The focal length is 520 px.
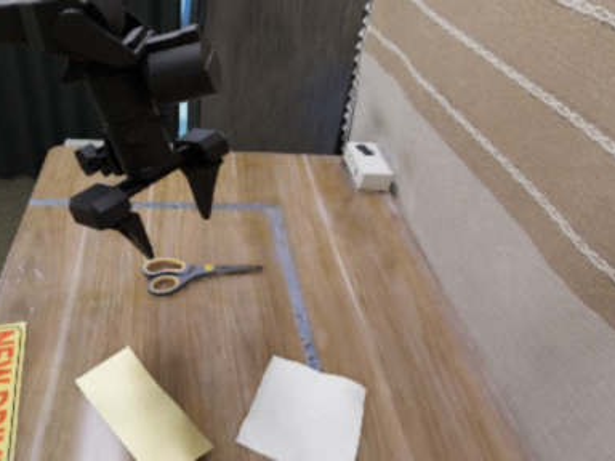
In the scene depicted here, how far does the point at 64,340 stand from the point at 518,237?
2.138ft

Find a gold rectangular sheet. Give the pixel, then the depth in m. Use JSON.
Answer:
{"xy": [159, 418], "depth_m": 0.654}

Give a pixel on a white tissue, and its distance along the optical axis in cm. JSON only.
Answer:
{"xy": [290, 394], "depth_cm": 71.7}

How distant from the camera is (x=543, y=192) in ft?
2.23

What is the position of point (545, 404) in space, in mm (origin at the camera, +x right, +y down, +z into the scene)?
(309, 226, 692)

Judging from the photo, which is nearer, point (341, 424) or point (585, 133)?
point (585, 133)

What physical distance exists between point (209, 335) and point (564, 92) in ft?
1.89

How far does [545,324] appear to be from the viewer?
675 mm

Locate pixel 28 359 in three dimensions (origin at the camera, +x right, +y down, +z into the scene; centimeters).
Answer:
(-37.9, 17.5, 69.5)

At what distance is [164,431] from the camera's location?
2.104 ft

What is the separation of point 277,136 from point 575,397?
1.93 meters

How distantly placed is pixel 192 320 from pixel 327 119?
1664mm

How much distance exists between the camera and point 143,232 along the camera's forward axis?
553mm

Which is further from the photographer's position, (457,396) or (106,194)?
(457,396)

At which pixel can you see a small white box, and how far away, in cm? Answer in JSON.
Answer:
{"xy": [369, 156], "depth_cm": 119.2}

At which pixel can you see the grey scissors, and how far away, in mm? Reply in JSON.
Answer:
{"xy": [189, 272], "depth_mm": 864}

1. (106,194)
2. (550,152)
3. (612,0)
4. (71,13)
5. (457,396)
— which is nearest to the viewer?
(71,13)

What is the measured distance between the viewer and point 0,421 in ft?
2.03

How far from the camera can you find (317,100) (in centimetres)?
226.7

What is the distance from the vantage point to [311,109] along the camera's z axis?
2298 millimetres

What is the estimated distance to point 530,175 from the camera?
706mm
